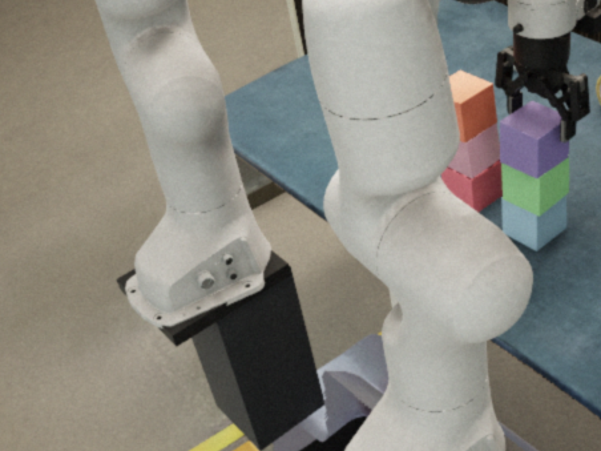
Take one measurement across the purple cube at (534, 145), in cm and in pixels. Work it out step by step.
True span ≈ 9.6 cm
Endpoints: (513, 112), (550, 169)
Span in pixels = sqrt((550 - 513)^2 + (169 - 112)^2) = 68 px
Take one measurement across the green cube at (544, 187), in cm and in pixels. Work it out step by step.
True span ≈ 9.7 cm
Endpoints: (502, 192), (569, 185)
Span in pixels = sqrt((569 - 502)^2 + (192 - 185)^2) = 67 px
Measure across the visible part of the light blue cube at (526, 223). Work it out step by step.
True span ≈ 9.7 cm
Endpoints: (502, 224), (566, 223)
Span in pixels = sqrt((566 - 502)^2 + (224 - 223)^2) = 64 px
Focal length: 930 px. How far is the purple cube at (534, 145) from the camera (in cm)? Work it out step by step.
Distance from the camera = focal length * true span / span in pixels = 930 * 9.6 / 68 = 131.3 cm
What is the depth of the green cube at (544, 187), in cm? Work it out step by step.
Distance from the camera = focal length * true span / span in pixels = 930 * 9.7 / 67 = 134.6 cm
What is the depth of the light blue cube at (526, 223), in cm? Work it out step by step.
Distance from the camera = focal length * true span / span in pixels = 930 * 9.7 / 64 = 141.0 cm
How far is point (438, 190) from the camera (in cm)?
88.2
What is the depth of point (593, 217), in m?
1.439
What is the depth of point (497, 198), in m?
1.496
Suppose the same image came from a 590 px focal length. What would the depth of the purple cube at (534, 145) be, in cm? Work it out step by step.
Distance from the camera = focal length * true span / span in pixels = 590 * 9.6 / 68 = 83.3 cm
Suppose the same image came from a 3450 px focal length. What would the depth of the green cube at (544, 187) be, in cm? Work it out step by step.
Distance from the camera = focal length * true span / span in pixels = 3450 * 9.7 / 67 = 499.5 cm
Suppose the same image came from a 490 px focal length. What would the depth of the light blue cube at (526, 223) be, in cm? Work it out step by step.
Distance from the camera = focal length * true span / span in pixels = 490 * 9.7 / 64 = 74.3 cm
